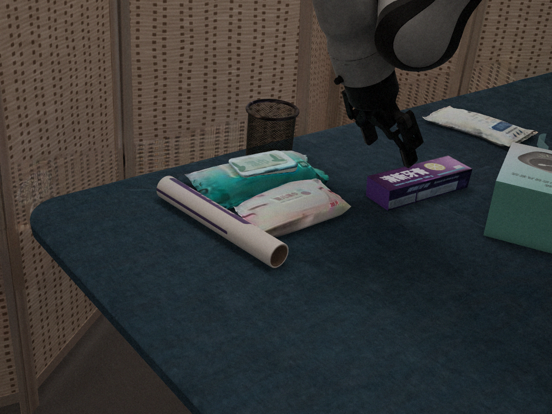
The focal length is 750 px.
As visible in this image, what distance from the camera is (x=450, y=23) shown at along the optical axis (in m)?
0.87

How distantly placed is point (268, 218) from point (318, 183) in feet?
0.49

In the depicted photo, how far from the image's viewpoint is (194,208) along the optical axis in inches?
43.35

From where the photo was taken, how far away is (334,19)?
96.9cm

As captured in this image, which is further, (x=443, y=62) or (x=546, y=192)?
(x=546, y=192)

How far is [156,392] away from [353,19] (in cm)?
119.0

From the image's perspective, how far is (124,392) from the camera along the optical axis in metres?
1.84

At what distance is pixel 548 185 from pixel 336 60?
1.191 ft

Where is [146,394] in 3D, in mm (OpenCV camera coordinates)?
(-315, 458, 1839)

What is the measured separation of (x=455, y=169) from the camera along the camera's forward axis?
125.7 centimetres

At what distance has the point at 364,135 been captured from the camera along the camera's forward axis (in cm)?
118.6

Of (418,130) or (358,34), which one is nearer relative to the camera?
(358,34)

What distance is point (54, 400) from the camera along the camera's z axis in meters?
1.80

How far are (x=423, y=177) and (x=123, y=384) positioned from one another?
1015mm

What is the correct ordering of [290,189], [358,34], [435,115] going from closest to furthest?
[358,34], [290,189], [435,115]

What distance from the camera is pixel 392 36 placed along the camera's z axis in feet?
2.91

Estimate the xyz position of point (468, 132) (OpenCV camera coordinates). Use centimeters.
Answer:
(37.9, -14.7, 148.5)

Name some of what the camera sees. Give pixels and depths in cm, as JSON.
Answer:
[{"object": "white tissue pack", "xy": [473, 121], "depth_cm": 149.6}, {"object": "purple toothpaste box", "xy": [424, 177], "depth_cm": 122.3}]
